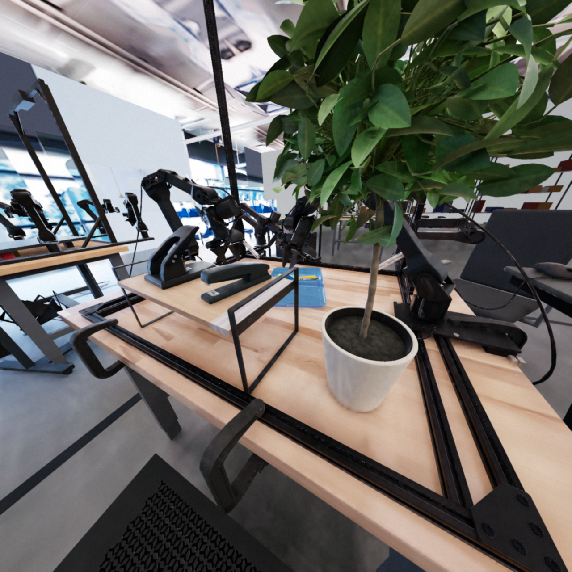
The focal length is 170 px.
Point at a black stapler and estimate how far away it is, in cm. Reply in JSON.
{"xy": [221, 273], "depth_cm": 31.7}
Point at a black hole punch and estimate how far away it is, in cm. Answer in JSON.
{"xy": [174, 265], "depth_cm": 38.7}
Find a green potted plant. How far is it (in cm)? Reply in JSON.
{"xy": [473, 40], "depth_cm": 9.6}
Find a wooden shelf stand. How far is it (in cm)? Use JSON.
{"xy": [258, 298], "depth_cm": 32.8}
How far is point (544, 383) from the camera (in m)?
1.160
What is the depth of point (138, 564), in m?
0.323
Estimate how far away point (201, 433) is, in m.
0.962
